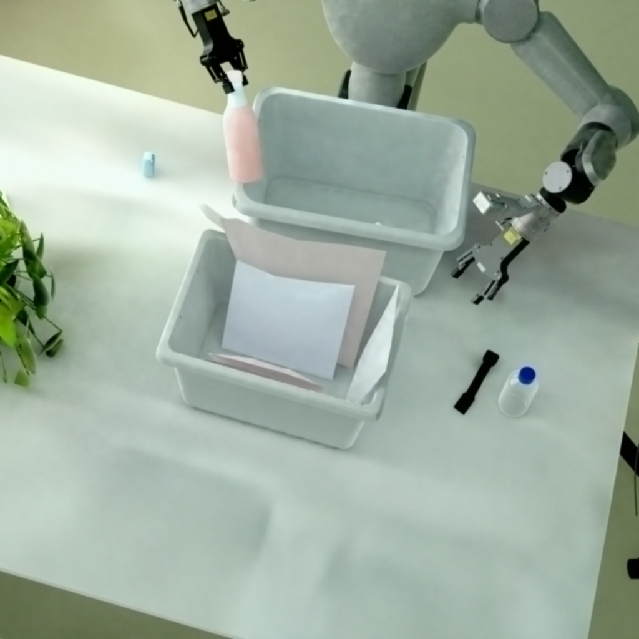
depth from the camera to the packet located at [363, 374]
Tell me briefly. 2.25 meters or so.
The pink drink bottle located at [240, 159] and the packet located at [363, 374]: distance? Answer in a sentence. They're about 0.45 meters apart.
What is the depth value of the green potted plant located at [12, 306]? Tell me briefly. 2.23 meters from the camera.
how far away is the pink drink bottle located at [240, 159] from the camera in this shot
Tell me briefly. Looks like 2.25 meters.
